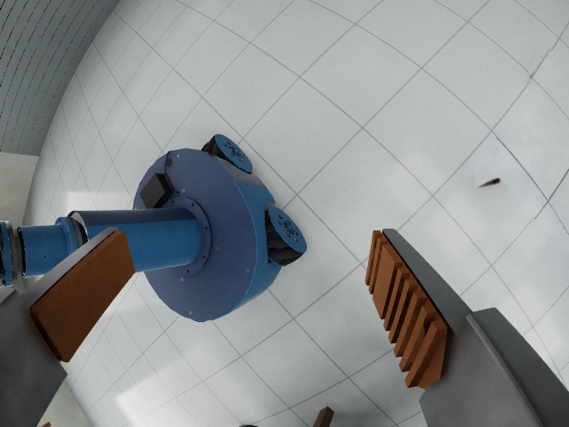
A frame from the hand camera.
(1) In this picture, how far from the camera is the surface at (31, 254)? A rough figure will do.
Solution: about 0.34 meters
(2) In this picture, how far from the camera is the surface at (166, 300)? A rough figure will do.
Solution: about 0.85 meters
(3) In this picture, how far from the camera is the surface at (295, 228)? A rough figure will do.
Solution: about 0.92 meters
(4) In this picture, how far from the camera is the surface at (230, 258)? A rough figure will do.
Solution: about 0.75 meters
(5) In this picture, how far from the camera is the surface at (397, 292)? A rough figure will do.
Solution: about 0.05 meters
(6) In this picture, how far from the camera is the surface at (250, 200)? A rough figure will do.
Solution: about 0.76 meters
